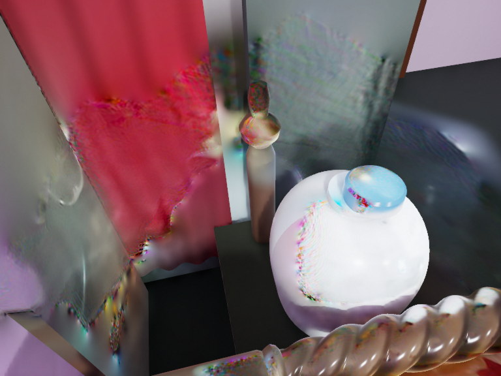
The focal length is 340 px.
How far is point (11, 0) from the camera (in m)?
0.490
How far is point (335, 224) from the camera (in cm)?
51.1
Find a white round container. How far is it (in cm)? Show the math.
Position in the image: (317, 231)
Endpoints: (272, 269), (424, 224)
Size in pixels = sqrt((424 - 272)**2 + (269 - 224)**2) = 159 px
Physical size ~ 25.3 cm
Distance from the camera = focal length * physical size / size in pixels = 340 * 25.3 / 159 = 54.1 cm
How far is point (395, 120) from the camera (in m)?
1.665
